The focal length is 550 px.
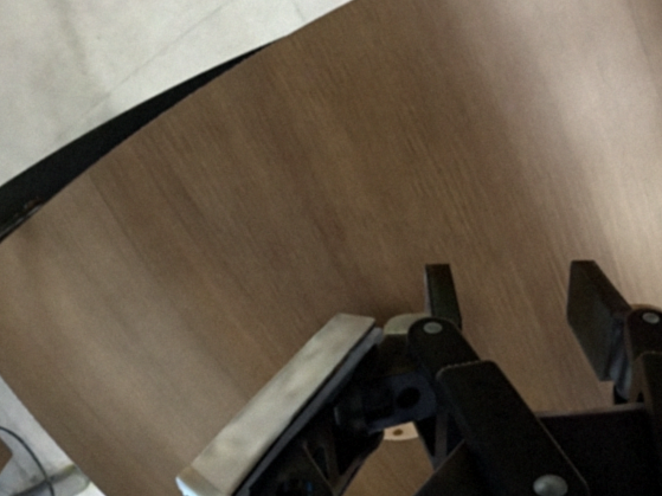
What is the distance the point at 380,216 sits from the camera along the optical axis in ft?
0.763

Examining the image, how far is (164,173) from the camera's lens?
0.237 m

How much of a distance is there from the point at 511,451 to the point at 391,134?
0.539 ft

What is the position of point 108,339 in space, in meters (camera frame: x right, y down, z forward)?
(-0.120, 0.046, 0.274)

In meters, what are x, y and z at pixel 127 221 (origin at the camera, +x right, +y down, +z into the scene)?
(-0.097, -0.013, 0.248)

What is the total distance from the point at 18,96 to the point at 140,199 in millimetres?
962

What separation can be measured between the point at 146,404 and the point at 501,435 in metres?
0.253

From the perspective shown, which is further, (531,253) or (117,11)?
(117,11)

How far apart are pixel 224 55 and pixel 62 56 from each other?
1.114 feet

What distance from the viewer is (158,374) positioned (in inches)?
10.96

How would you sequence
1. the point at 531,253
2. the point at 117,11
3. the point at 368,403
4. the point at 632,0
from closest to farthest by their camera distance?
the point at 368,403, the point at 632,0, the point at 531,253, the point at 117,11

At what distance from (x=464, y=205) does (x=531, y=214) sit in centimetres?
3.0

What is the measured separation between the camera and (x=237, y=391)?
0.276 metres

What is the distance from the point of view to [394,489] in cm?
29.1

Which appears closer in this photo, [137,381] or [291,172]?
[291,172]

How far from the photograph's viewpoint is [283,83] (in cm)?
21.7

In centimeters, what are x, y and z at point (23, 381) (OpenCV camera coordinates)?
(-19.2, 7.7, 29.5)

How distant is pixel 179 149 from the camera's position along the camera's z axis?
0.232 m

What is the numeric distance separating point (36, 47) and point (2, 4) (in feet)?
0.441

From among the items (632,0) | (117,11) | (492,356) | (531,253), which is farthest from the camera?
(117,11)

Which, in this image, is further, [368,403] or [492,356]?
[492,356]

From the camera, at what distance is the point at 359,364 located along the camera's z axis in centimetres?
11.0

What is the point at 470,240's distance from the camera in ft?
0.760
